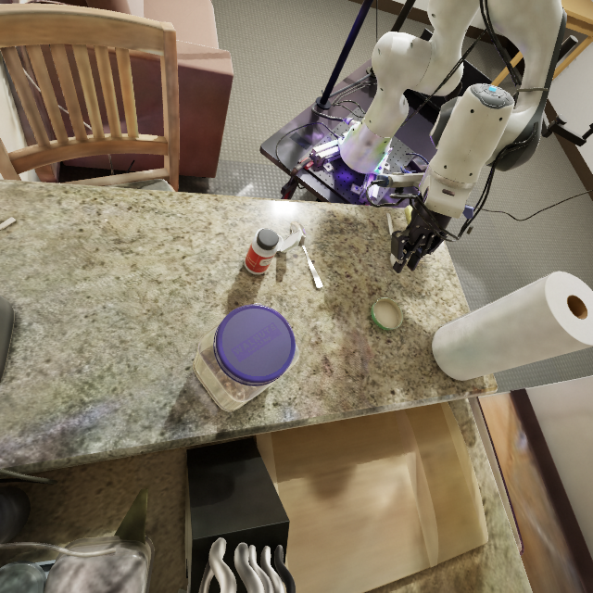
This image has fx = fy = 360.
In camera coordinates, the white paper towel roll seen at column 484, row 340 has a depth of 0.669m.
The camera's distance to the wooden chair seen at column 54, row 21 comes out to 0.755m.
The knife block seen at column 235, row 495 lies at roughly 0.531m from the camera.
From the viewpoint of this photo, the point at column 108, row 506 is 0.592m away.
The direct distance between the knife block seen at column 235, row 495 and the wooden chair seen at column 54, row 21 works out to 1.004m.
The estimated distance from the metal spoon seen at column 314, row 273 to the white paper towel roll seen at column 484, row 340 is 0.356m.
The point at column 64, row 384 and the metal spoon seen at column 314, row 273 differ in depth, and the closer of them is the point at column 64, row 384.
